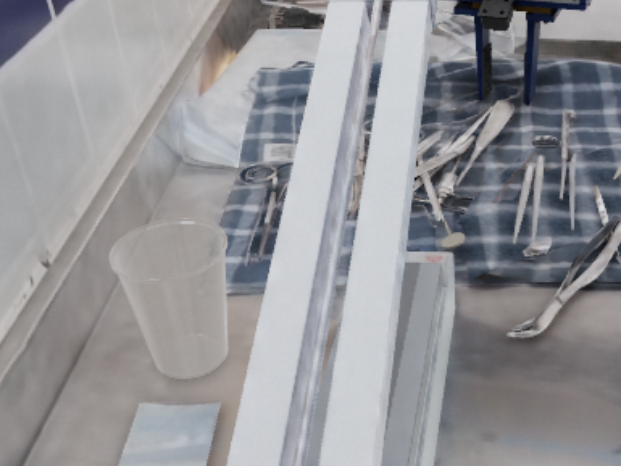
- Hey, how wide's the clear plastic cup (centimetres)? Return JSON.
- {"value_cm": 5.8}
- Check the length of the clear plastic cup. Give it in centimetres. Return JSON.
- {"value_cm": 9.9}
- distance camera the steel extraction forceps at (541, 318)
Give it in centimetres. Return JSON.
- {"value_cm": 64.1}
